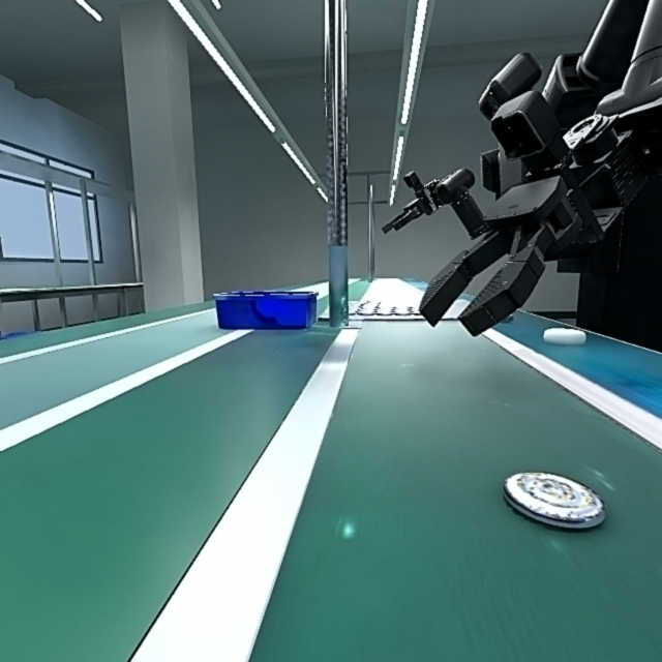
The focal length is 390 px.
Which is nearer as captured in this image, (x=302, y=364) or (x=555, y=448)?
(x=555, y=448)

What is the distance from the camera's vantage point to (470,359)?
548mm

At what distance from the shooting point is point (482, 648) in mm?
132

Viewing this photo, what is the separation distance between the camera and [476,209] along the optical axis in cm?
140.2

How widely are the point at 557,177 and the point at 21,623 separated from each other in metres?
0.492

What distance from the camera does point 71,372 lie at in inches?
20.07

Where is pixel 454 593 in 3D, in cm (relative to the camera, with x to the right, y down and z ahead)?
(4.8, 10.3, 15.4)

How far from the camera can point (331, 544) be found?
7.20 inches

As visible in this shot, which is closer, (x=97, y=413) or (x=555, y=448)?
(x=555, y=448)

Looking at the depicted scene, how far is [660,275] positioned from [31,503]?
1190mm

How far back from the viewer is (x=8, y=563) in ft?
0.562

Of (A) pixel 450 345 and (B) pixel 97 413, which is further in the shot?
(A) pixel 450 345

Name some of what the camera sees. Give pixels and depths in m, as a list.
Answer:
- gray board [380,318]: 0.966 m
- blue parts bin [256,307]: 0.834 m
- silver disc [521,492]: 0.208 m

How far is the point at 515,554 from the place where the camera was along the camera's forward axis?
0.174 m

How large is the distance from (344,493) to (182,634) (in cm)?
10.6

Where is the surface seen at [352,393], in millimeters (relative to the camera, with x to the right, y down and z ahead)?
(22, 64, 406)

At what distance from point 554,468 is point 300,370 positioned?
0.305m

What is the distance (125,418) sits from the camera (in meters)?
0.341
